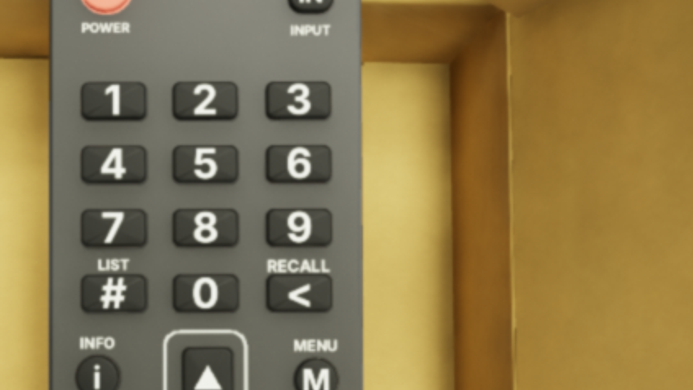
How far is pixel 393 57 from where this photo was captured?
271 mm

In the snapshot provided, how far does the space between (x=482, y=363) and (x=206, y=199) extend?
0.241 feet

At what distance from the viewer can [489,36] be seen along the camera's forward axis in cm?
24.8

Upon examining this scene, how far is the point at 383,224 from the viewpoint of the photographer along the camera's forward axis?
0.269 m

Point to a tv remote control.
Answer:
[144, 23]

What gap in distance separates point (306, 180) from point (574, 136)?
1.85 inches

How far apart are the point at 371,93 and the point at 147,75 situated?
8.2cm

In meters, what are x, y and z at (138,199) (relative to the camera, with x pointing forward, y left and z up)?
(0.197, 0.032, -0.001)

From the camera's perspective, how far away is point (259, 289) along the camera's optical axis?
7.78 inches

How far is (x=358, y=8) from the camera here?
20.4 cm

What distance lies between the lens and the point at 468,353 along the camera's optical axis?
25.6cm

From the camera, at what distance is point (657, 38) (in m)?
0.201

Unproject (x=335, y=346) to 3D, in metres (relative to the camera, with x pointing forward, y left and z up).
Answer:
(0.198, 0.002, -0.023)

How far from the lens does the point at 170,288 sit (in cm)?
19.6
